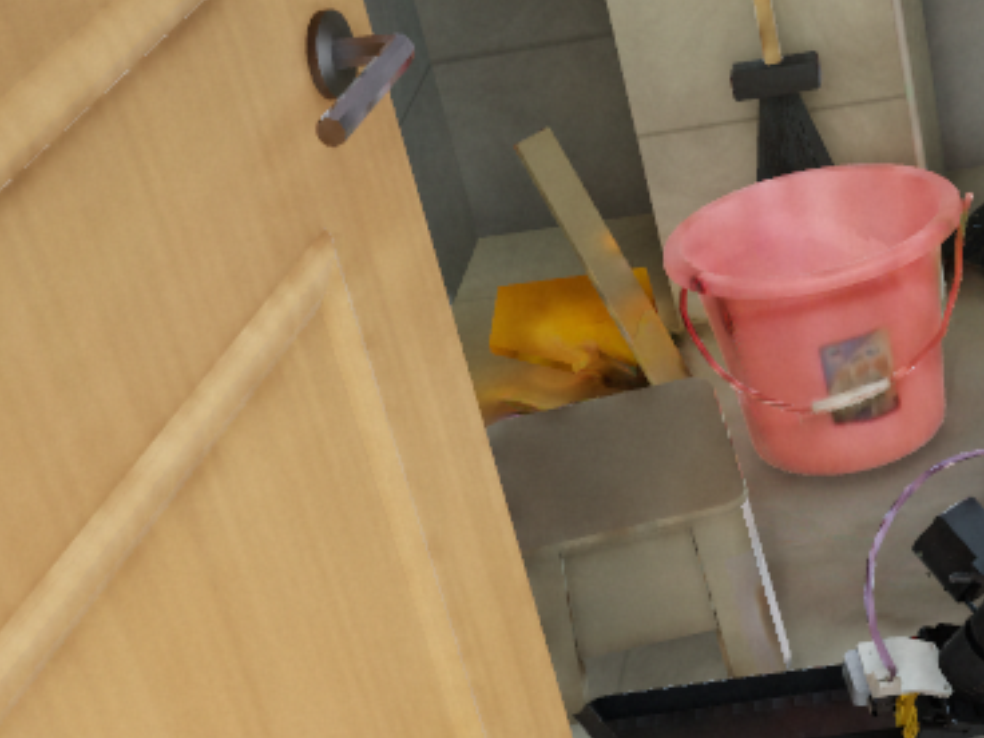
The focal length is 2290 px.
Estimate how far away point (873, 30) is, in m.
2.848
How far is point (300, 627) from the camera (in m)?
1.294
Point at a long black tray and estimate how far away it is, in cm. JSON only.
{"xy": [824, 717], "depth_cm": 208.1}
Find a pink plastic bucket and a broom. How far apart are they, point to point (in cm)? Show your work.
Pink plastic bucket: at (870, 373), depth ≈ 263.3 cm
Broom: at (790, 127), depth ≈ 287.6 cm
Offset across the image ≈ 33.7 cm
Depth offset = 287.6 - 263.3 = 24.3 cm
Straight-line distance = √(offset across the image² + depth offset²) = √(33.7² + 24.3²) = 41.5 cm
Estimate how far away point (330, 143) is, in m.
1.234
